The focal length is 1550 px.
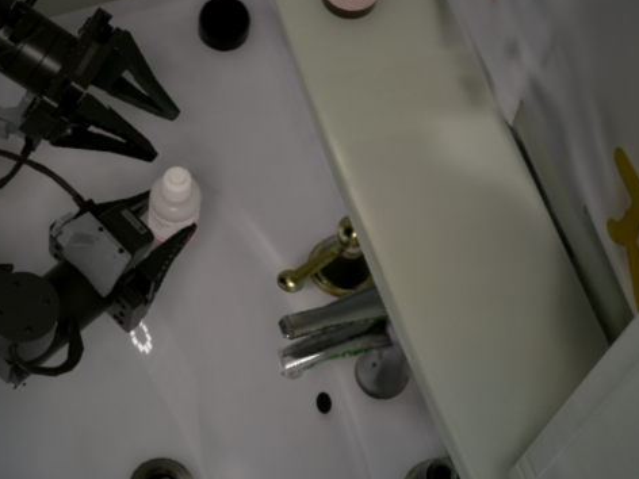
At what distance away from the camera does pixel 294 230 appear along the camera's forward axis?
1.436 m

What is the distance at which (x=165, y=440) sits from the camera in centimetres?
149.0

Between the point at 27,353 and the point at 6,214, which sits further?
the point at 6,214

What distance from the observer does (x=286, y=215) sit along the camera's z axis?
4.729 ft

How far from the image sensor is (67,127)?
1.195 meters

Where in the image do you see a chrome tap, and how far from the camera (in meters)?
(355, 317), 1.185 meters

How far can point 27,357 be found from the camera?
1.212 m

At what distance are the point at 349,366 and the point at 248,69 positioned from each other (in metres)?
0.315

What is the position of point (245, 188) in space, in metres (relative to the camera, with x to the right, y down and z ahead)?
(-0.069, -0.048, 1.448)

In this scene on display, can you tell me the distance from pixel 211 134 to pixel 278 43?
11.7 cm

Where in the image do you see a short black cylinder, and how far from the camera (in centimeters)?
[230,19], 151.3 centimeters

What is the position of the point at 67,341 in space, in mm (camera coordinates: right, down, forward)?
(-208, 84, 1269)

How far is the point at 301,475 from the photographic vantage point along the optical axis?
1426 millimetres

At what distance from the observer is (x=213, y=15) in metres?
1.493

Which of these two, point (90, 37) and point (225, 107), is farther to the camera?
point (225, 107)

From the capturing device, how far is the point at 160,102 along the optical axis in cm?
123.4

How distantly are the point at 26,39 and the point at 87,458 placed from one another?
0.473m

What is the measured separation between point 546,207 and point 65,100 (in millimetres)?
388

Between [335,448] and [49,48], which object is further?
[335,448]
